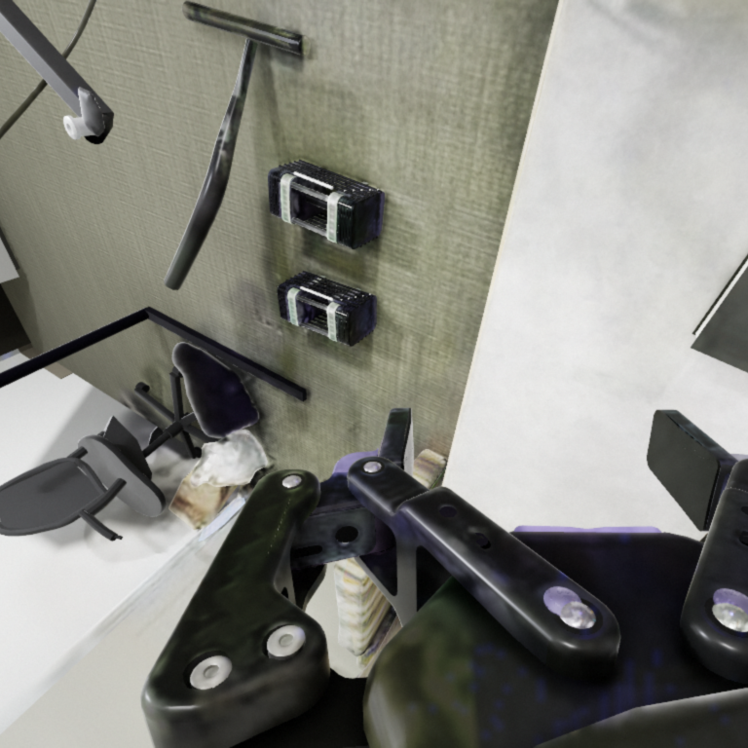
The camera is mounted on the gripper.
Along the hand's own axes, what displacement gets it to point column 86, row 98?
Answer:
left by 12.1 inches, up by 6.0 inches, forward by 10.1 inches
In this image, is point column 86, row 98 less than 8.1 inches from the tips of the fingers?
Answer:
no
